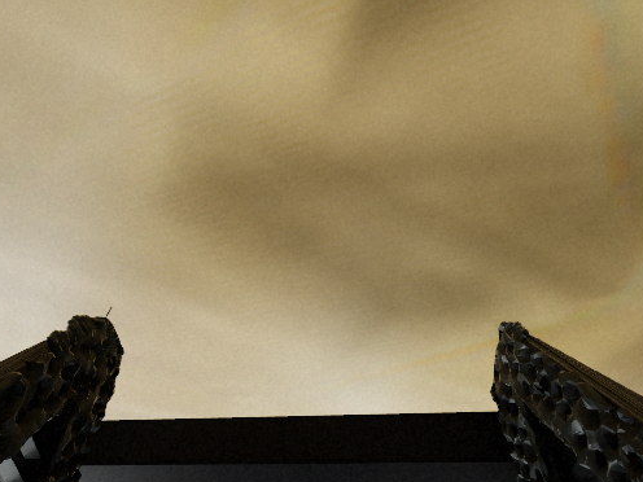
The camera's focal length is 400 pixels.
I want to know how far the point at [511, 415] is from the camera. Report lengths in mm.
It's 91 millimeters away.

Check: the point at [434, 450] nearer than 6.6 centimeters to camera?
no

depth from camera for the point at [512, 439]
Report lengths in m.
Around 0.090 meters.

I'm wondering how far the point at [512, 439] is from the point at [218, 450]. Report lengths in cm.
Roughly 7.0 centimeters in a straight line.

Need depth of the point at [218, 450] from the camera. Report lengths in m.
The point at [218, 450] sits about 0.104 meters away.

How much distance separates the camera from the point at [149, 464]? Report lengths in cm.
Close to 10.4 centimeters.

